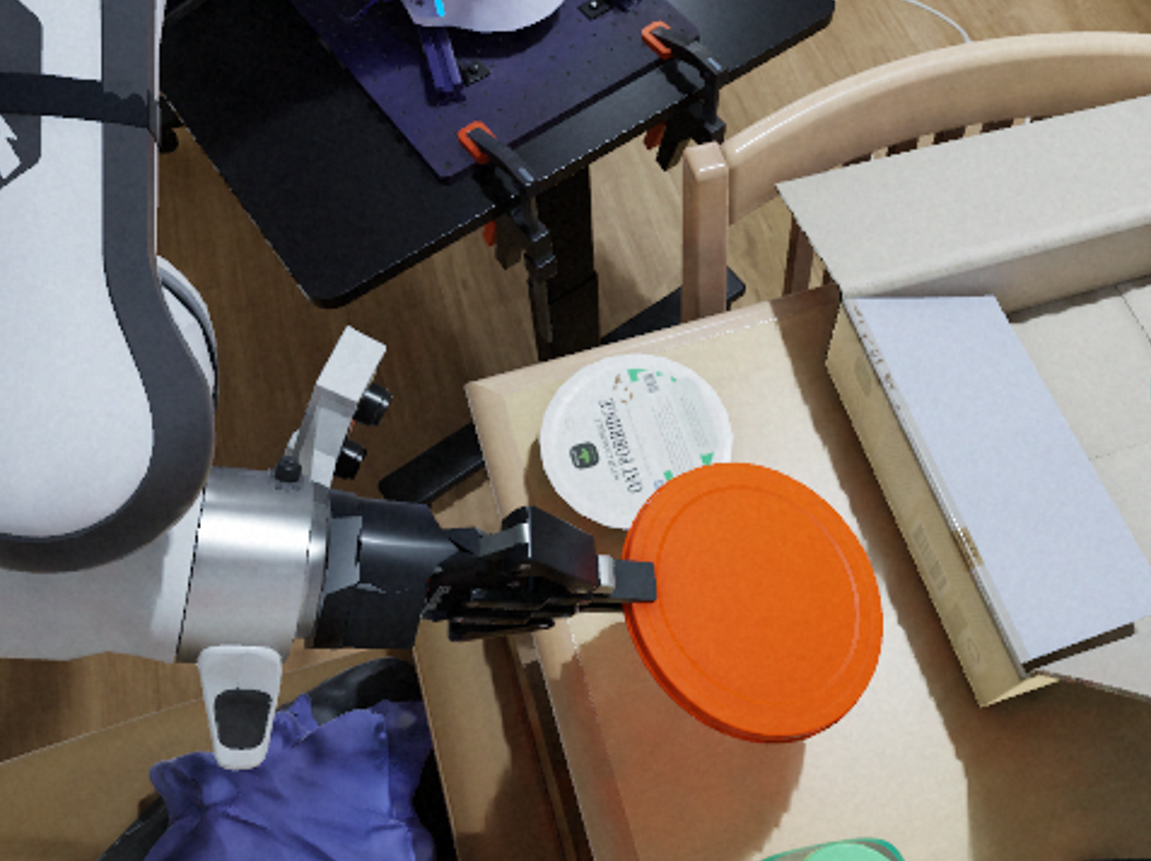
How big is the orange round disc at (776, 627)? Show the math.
Actual size ≈ 15.7 cm
Endpoints: (648, 499), (854, 705)
Size in the image = sqrt((854 - 648)^2 + (705 - 499)^2) = 291 px
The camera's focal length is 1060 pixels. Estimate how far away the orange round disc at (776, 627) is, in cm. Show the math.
Distance = focal length * actual size / size in the image = 1060 * 15.7 / 291 = 57.2 cm
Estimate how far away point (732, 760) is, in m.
0.69
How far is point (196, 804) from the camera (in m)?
0.87
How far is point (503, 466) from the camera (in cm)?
79.0
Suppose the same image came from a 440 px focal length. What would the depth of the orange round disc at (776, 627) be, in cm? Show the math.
Distance = focal length * actual size / size in the image = 440 * 15.7 / 291 = 23.7 cm
